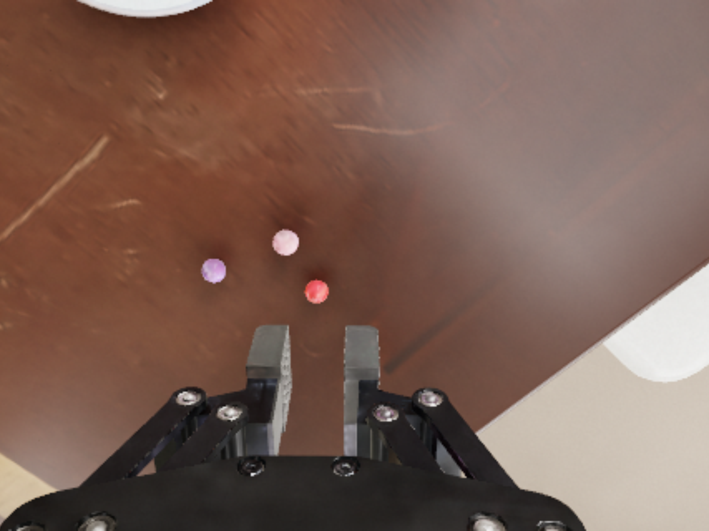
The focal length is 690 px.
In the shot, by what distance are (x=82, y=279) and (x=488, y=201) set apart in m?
0.119

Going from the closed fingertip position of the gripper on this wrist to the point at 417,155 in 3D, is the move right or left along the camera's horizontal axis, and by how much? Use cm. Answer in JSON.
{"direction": "right", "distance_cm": 2.6}

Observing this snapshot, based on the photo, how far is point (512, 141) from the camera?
183mm

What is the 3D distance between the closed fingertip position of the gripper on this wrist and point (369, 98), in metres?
0.067

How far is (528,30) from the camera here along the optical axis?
17.1cm

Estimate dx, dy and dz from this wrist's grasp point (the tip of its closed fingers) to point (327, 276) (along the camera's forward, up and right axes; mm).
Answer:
(30, 20, 1)

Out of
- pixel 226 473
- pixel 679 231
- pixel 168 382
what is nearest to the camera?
pixel 226 473

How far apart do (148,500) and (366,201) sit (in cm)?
10.3

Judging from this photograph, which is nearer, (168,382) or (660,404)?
(168,382)

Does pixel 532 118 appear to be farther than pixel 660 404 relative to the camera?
No

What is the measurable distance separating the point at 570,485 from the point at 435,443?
48.29 inches

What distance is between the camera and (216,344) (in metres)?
0.211

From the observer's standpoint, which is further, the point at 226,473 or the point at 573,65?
the point at 573,65

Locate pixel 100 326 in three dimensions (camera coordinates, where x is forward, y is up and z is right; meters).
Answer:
(0.208, -0.018, -0.076)

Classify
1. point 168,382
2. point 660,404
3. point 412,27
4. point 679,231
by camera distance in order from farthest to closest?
point 660,404
point 168,382
point 679,231
point 412,27

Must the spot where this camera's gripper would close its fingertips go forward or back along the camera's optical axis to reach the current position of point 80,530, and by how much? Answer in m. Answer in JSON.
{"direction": "back", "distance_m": 0.064}

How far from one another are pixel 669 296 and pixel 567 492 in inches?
24.36

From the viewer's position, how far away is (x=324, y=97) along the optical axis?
0.178m

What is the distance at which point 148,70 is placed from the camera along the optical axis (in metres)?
0.176

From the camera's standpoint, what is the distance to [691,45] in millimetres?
172

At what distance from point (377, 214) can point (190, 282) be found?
58 mm

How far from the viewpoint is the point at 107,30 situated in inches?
6.75

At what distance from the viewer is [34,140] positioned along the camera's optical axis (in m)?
0.184

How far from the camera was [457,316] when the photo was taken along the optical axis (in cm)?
20.6

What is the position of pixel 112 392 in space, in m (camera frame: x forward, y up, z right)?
(0.219, -0.040, -0.076)

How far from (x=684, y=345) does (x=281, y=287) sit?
717 mm

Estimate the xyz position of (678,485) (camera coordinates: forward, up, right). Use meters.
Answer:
(1.245, -0.397, 0.584)
